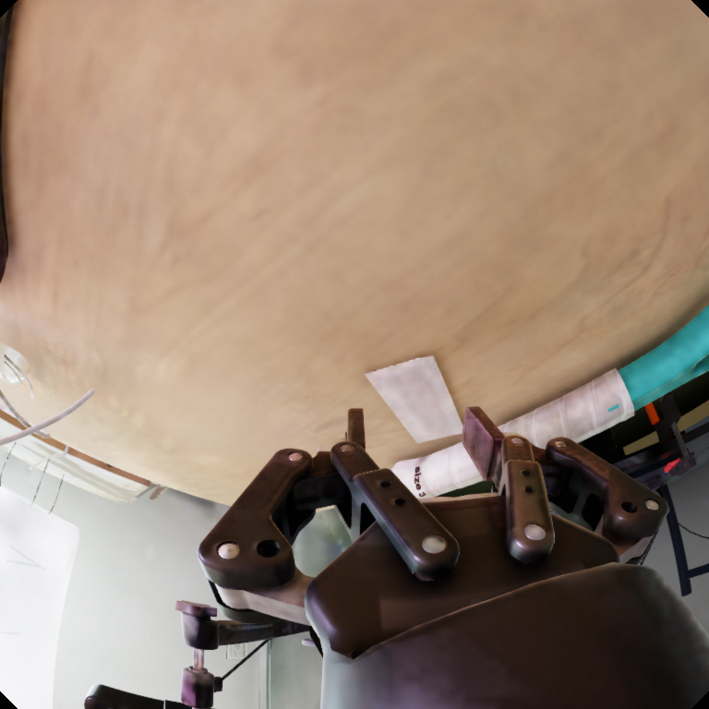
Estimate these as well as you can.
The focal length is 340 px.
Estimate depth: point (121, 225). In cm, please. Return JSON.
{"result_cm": 9.9}
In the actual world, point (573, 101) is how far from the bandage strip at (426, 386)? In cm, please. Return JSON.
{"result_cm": 14.8}
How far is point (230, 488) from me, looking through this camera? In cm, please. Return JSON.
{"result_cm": 34.2}
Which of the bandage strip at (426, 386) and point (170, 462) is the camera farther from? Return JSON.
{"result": "point (170, 462)"}
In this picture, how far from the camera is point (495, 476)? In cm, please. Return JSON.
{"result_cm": 12.5}
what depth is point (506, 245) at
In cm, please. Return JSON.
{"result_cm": 11.1}
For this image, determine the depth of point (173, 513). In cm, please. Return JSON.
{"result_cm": 105.8}
